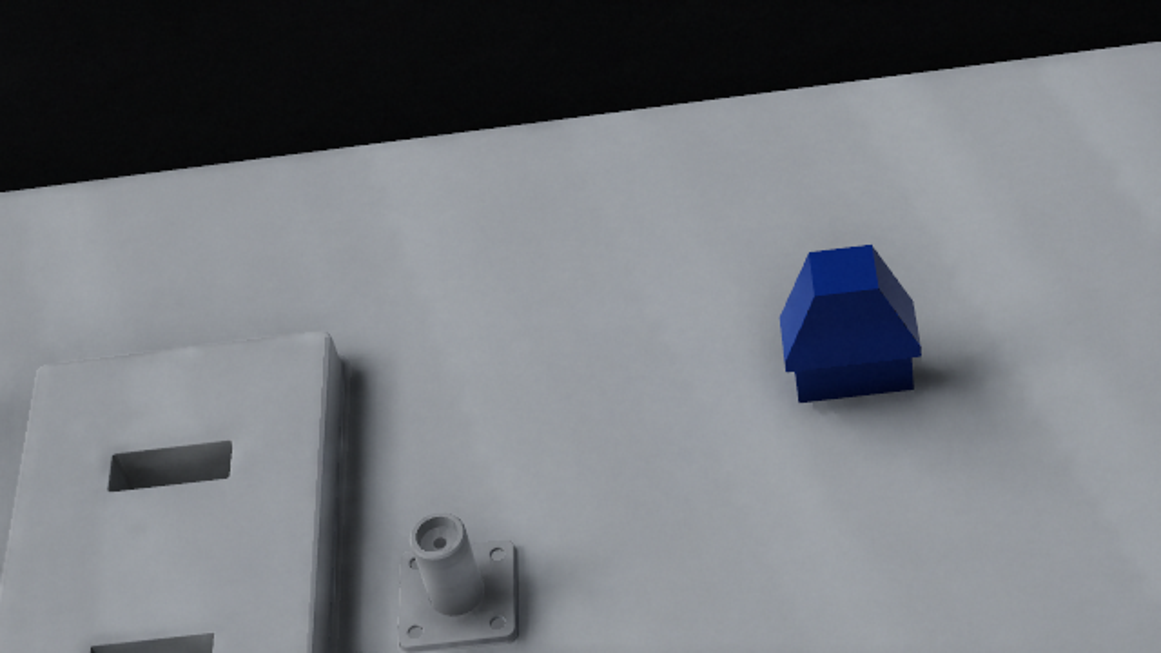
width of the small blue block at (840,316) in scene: 2.1 centimetres.
